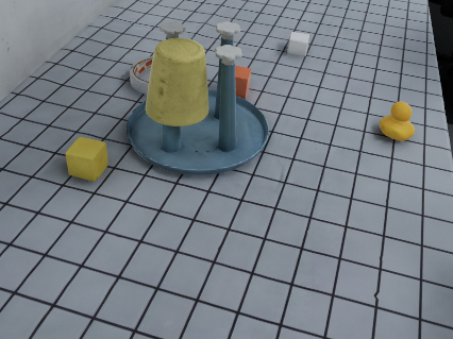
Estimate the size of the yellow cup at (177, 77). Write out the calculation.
True size: about 10.1 cm
Edge pixels: (177, 38), (177, 126)
Size in pixels = 126 - 38 = 88 px
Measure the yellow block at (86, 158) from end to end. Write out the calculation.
True size: about 5.2 cm
Edge pixels: (65, 153), (108, 164)
Size in pixels = sqrt((108 - 65)^2 + (164 - 153)^2) = 44 px
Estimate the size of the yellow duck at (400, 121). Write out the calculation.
True size: about 4.6 cm
Edge pixels: (387, 135), (411, 111)
Size in pixels = sqrt((411 - 387)^2 + (135 - 111)^2) = 34 px
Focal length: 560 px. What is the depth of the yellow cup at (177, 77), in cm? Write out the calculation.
Distance = focal length * true size / size in pixels = 560 * 10.1 / 88 = 64.3 cm
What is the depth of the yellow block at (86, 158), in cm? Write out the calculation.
Distance = focal length * true size / size in pixels = 560 * 5.2 / 44 = 66.2 cm
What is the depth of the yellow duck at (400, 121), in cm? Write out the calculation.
Distance = focal length * true size / size in pixels = 560 * 4.6 / 34 = 75.8 cm
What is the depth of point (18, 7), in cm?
77.2
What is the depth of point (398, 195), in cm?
65.3
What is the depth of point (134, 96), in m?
0.798
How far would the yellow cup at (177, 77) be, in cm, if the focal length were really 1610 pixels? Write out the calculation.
Distance = focal length * true size / size in pixels = 1610 * 10.1 / 88 = 184.8 cm
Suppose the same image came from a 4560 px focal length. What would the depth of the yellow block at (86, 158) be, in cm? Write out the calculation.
Distance = focal length * true size / size in pixels = 4560 * 5.2 / 44 = 538.9 cm
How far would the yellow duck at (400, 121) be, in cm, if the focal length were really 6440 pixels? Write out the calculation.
Distance = focal length * true size / size in pixels = 6440 * 4.6 / 34 = 871.3 cm
